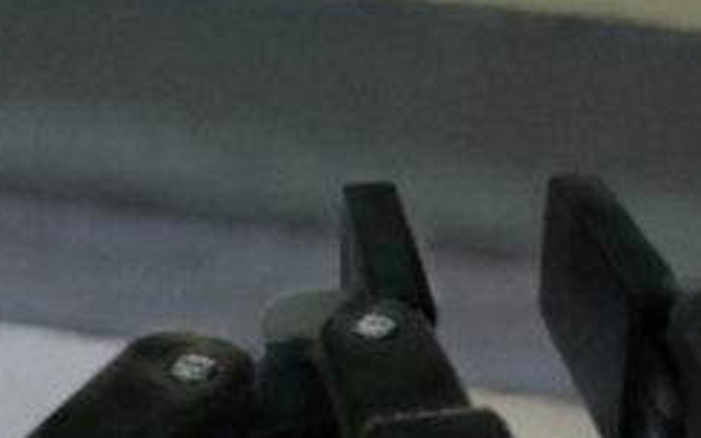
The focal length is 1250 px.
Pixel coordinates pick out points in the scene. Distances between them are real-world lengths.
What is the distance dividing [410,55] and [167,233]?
0.236ft

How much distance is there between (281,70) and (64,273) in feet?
0.288

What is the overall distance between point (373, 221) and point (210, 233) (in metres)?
0.140

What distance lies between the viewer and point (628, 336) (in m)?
0.138

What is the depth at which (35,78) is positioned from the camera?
0.306 metres

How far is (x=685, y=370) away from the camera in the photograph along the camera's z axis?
0.407 feet

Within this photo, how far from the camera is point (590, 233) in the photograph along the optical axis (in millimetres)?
151

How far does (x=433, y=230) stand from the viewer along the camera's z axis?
306mm

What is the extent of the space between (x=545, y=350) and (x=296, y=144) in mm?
102

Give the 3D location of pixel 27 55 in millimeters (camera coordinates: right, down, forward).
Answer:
(-80, -40, 305)

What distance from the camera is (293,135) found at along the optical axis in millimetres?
304

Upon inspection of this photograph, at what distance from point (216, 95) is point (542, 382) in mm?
130

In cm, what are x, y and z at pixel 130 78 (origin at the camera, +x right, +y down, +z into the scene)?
(-5.4, -3.5, 30.5)

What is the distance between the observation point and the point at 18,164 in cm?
31.0

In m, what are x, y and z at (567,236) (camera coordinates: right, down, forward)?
(0.027, 0.002, 0.159)

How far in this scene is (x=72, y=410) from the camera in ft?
0.363

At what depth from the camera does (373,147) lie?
0.996 feet
